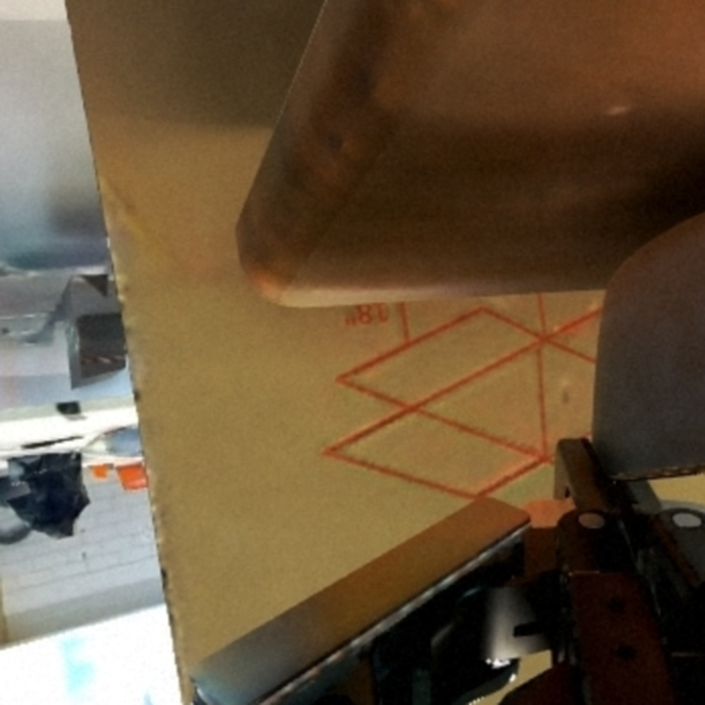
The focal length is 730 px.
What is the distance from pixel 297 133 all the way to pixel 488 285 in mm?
85

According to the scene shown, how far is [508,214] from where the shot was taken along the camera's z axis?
0.14m

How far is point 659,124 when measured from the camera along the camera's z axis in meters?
0.11

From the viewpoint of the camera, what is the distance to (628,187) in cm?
13.6

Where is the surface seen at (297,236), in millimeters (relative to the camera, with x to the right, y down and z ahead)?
(-9, -21, 142)

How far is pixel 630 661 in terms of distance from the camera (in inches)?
3.13

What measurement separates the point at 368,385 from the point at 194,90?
9.8 centimetres

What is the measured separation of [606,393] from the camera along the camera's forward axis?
148 mm

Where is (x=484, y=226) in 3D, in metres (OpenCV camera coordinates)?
(0.027, -0.024, 0.146)

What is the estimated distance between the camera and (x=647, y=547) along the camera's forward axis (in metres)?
0.12

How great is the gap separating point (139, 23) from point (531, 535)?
0.18m

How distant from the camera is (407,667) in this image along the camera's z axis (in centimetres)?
10.1

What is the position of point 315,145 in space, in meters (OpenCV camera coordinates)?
(-0.005, -0.031, 0.116)

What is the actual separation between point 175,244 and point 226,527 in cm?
8.1

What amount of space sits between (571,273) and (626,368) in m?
0.06

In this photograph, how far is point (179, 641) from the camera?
0.668 ft

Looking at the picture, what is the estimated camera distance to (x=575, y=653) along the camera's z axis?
8.4cm
